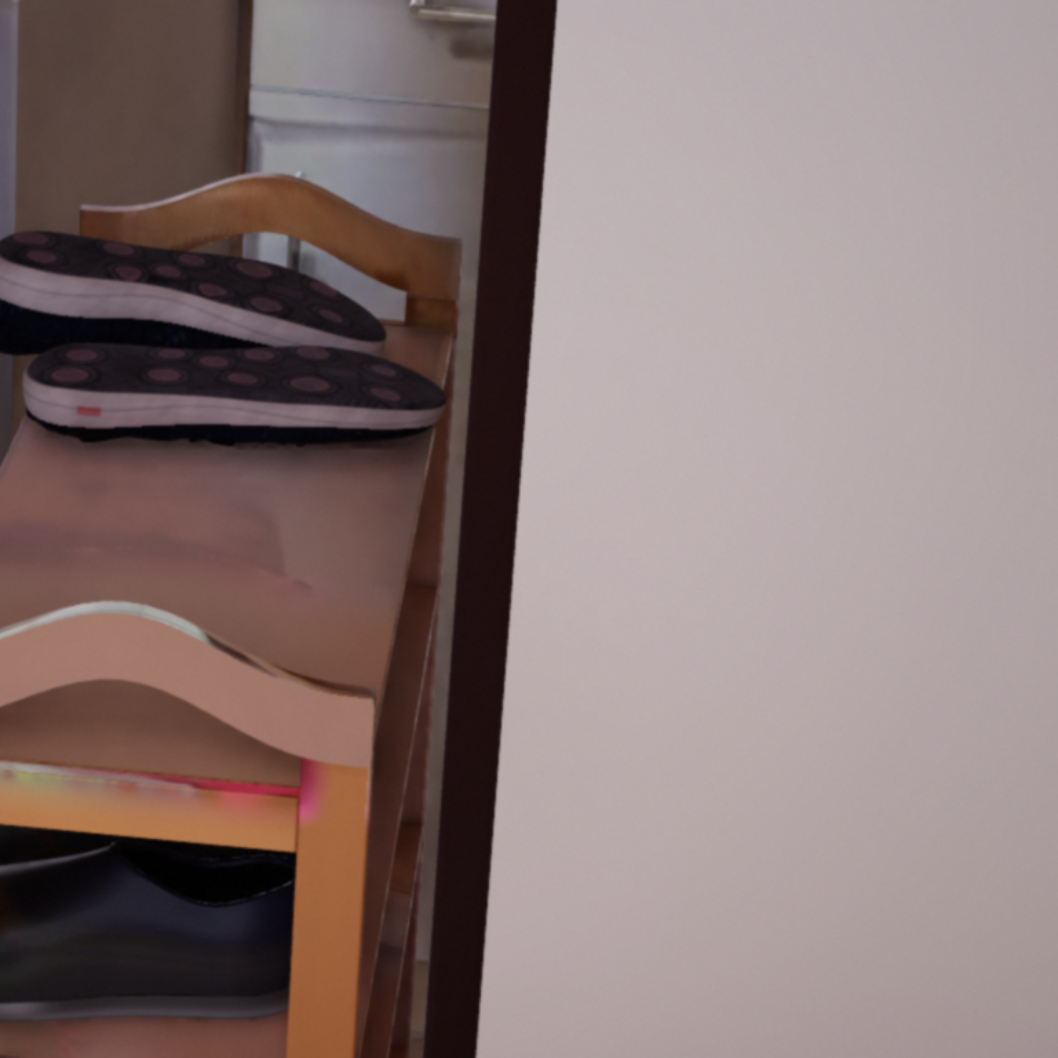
Length of the upturned shoe at pixel [331, 387] (longest side), in metres? Answer in JSON.
=> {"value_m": 0.26}
